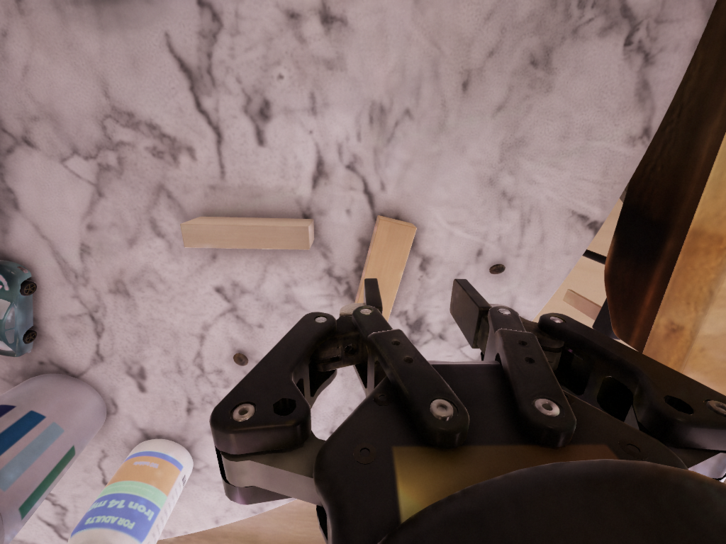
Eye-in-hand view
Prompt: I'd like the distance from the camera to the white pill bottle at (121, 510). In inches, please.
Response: 8.2 in

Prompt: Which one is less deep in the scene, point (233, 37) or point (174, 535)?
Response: Point (233, 37)

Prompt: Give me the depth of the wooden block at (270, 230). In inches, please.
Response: 7.0 in

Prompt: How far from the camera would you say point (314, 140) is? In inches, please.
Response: 7.3 in

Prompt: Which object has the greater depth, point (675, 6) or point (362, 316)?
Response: Point (675, 6)

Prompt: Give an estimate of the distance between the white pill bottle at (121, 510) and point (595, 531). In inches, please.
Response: 11.8 in

